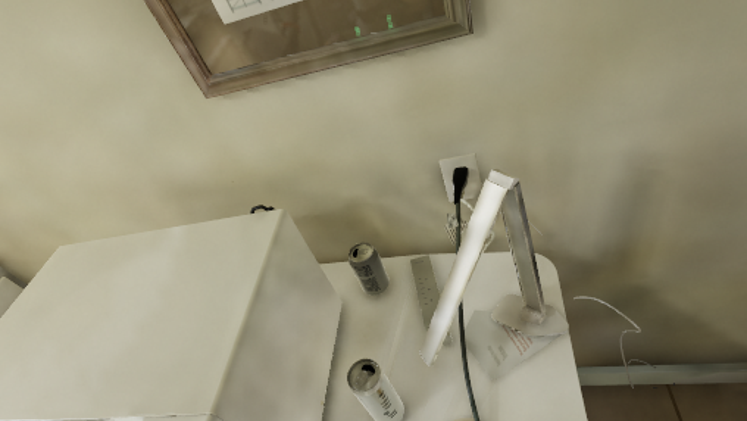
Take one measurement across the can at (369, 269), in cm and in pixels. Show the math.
Physical size ~ 12.4 cm
Opposite edges: (357, 244), (381, 292)
Size in the image = sqrt((381 - 357)**2 + (292 - 244)**2) = 54 px
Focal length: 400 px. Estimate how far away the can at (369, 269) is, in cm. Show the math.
Distance from the camera = focal length * physical size / size in the image = 400 * 12.4 / 54 = 91.9 cm
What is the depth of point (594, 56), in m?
0.62
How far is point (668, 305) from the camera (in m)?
1.05
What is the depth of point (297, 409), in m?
0.66
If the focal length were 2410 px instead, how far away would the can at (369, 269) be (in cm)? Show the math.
Distance from the camera = focal length * physical size / size in the image = 2410 * 12.4 / 54 = 553.4 cm
